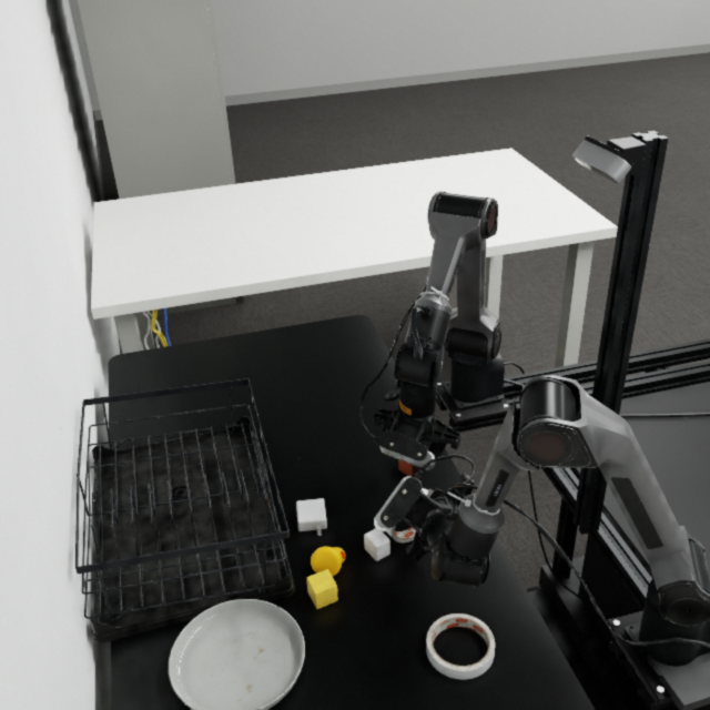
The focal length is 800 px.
Determine whether the spot at pixel 446,690 or the white cube at 374,538 is closer to the camera.
Answer: The spot at pixel 446,690.
what is distance between the yellow rubber duck at 332,557 and the white charger at 311,508
Answer: 0.12 m.
The white plate at 230,668 and the black dish rack at 98,567: distance?
Answer: 0.22 m.
